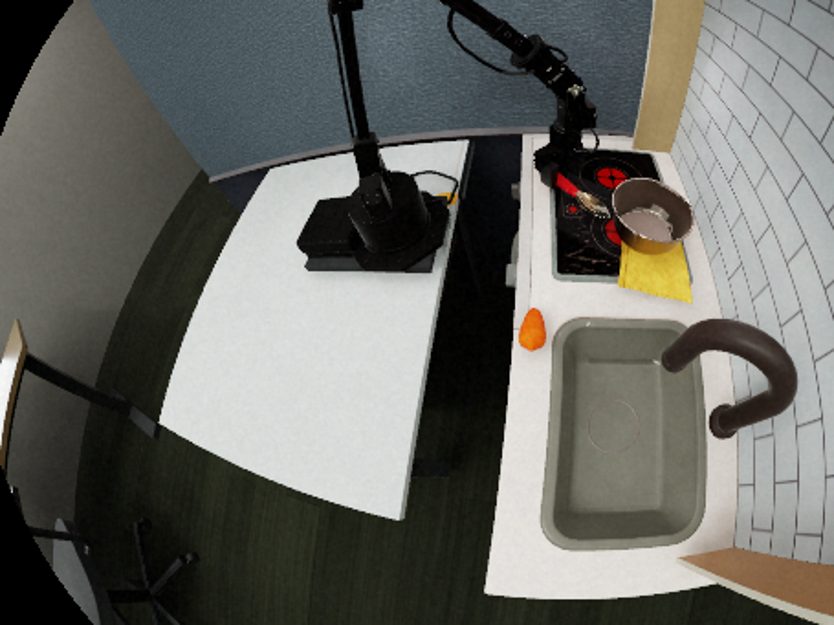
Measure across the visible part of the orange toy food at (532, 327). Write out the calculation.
Physical size ≈ 5.1 cm
Endpoints: (532, 307), (532, 351)
Size in pixels = 351 − 307 = 44 px
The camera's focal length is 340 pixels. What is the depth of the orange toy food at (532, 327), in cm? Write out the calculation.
Distance = focal length × physical size ÷ size in pixels = 340 × 5.1 ÷ 44 = 39.4 cm
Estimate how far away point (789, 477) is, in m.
0.183
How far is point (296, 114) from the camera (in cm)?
59.2
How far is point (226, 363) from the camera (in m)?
0.452
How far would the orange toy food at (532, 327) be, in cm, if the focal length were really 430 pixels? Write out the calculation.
Distance = focal length × physical size ÷ size in pixels = 430 × 5.1 ÷ 44 = 49.8 cm
